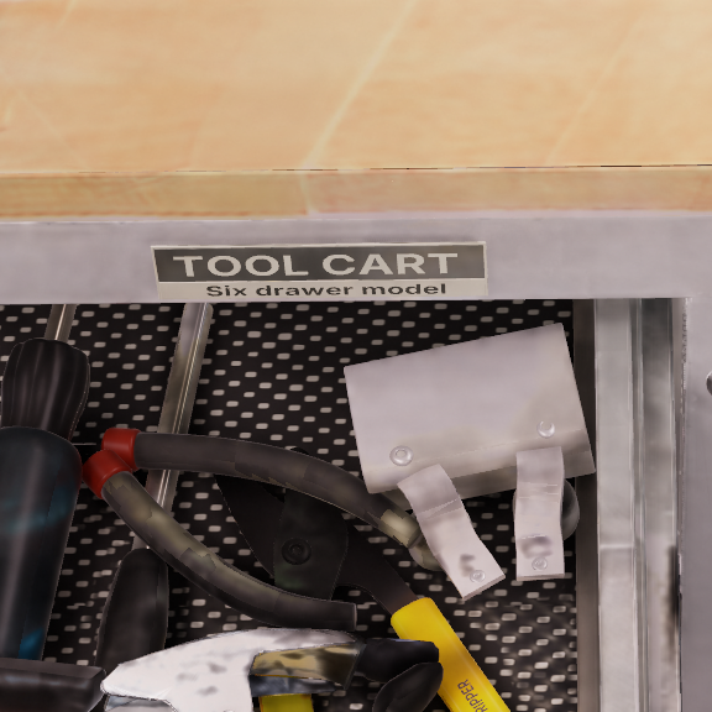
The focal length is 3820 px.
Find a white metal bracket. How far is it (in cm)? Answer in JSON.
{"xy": [427, 453], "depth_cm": 107.7}
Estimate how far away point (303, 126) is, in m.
1.042
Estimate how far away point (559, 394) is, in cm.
108.1
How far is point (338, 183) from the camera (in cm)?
103.4
